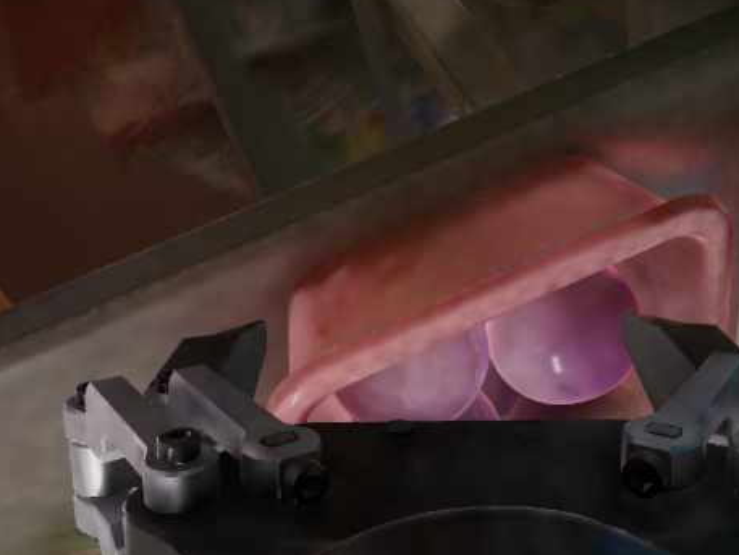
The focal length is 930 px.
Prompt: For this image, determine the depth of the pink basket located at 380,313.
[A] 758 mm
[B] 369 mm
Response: B

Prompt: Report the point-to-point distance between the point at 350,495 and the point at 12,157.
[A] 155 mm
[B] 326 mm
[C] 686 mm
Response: C

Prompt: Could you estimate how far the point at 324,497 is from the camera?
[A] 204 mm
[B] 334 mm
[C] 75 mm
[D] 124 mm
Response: D

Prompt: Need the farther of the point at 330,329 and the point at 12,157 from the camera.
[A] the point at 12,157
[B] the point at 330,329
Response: A

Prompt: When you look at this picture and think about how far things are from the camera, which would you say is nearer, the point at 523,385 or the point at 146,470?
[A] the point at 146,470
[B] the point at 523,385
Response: A

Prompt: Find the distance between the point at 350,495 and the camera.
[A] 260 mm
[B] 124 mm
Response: B

